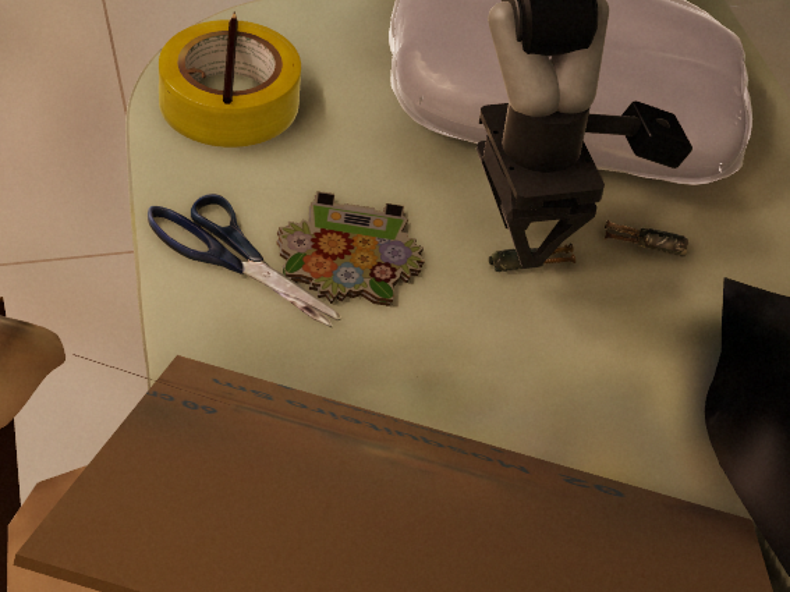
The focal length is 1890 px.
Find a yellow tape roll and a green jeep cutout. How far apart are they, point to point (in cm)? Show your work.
Yellow tape roll: at (243, 117), depth ≈ 152.6 cm
Green jeep cutout: at (332, 261), depth ≈ 144.3 cm
Difference across the image ≈ 13.2 cm
Depth difference = 152.6 − 144.3 = 8.3 cm
Total distance = √(difference across the image² + depth difference²) = √(13.2² + 8.3²) = 15.6 cm
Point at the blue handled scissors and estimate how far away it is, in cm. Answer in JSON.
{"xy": [245, 268], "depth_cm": 143.6}
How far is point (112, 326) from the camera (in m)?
2.416
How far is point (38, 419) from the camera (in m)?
2.297
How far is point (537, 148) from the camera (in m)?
1.338
